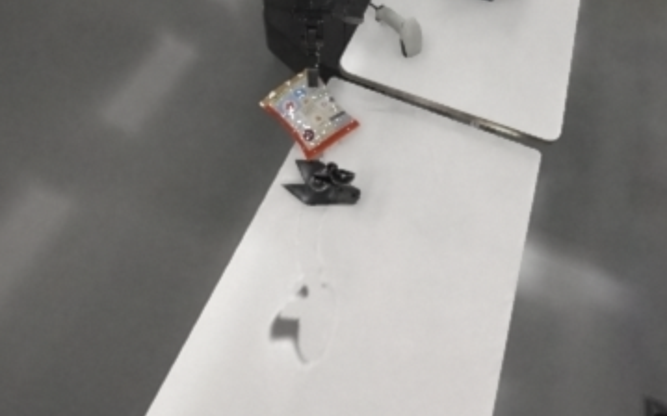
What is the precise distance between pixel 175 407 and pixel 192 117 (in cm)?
138.6

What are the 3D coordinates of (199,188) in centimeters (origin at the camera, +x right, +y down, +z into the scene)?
(-54.1, -9.0, 175.3)

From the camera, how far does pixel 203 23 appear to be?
2.126 meters

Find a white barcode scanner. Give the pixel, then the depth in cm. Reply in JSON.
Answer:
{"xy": [411, 41], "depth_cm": 105.7}

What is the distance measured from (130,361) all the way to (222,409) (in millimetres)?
861

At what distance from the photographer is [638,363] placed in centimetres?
151.8

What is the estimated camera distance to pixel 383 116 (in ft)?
3.496

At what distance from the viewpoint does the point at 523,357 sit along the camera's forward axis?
1.518 metres

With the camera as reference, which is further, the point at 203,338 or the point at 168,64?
the point at 168,64

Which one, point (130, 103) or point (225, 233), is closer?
point (225, 233)

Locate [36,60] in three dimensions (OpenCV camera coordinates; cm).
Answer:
(-135.8, -69.2, 198.9)

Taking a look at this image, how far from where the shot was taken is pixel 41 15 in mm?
2101

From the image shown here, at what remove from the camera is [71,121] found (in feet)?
6.109

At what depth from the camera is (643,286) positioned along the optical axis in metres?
1.635

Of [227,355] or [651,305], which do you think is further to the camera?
[651,305]

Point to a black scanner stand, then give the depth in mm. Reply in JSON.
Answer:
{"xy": [339, 182], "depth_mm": 806}

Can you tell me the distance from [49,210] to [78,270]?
11.35 inches

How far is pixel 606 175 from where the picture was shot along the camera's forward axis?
1843 millimetres

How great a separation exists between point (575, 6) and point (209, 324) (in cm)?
136.6
